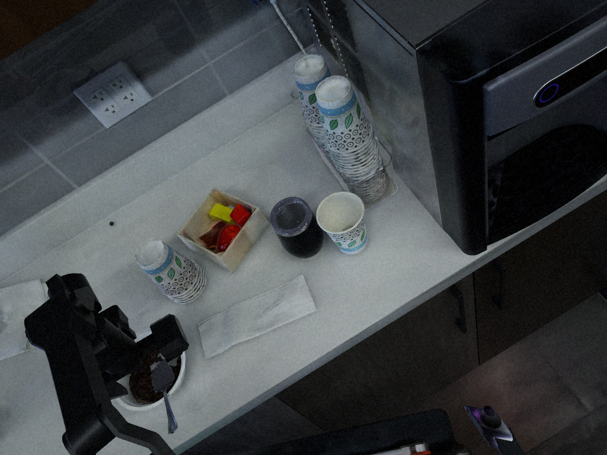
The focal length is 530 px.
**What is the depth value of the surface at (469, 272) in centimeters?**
98.7 cm

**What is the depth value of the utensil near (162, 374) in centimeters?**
99.2 cm

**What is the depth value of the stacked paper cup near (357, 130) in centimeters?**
90.8 cm

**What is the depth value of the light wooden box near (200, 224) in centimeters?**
115.4 cm

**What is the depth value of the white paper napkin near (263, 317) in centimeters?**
102.4 cm

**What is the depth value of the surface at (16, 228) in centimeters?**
120.2 cm

